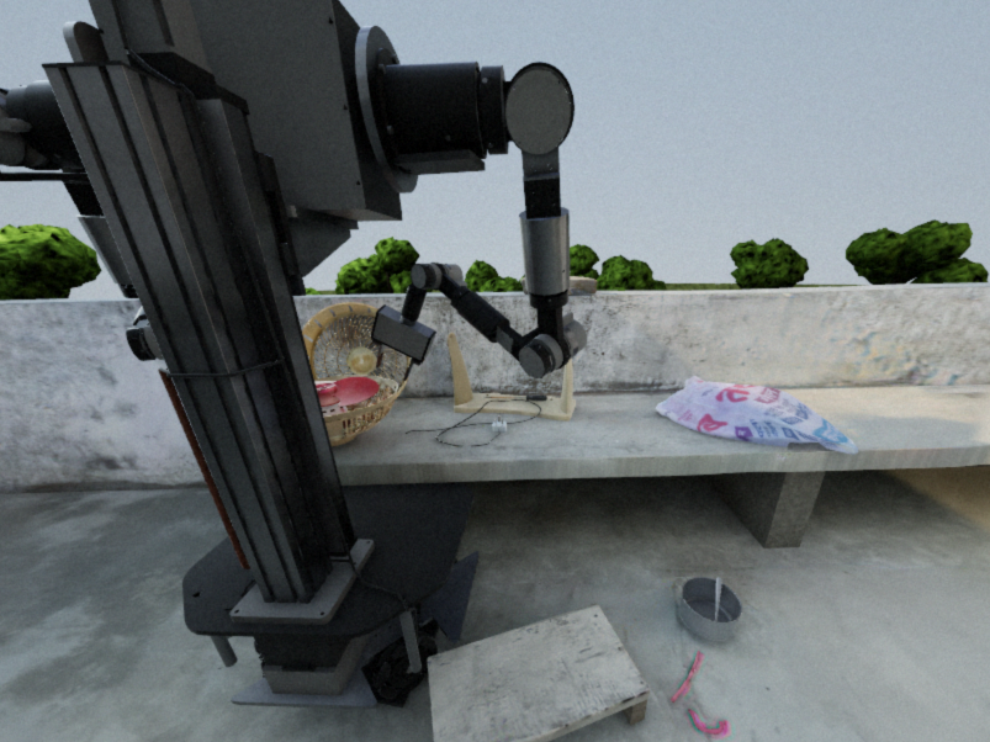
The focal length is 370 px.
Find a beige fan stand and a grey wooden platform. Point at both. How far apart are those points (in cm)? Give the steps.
Beige fan stand: pixel (462, 396), depth ≈ 131.1 cm
Grey wooden platform: pixel (565, 666), depth ≈ 75.6 cm
Gap across the image ≈ 67.5 cm
Depth gap = 131.1 − 75.6 = 55.5 cm
Distance = √(gap across the image² + depth gap²) = √(67.5² + 55.5²) = 87.4 cm
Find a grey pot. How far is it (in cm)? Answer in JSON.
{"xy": [699, 592], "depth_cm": 100.8}
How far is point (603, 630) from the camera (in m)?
0.83
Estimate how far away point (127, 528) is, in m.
1.33
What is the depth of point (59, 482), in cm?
154.8
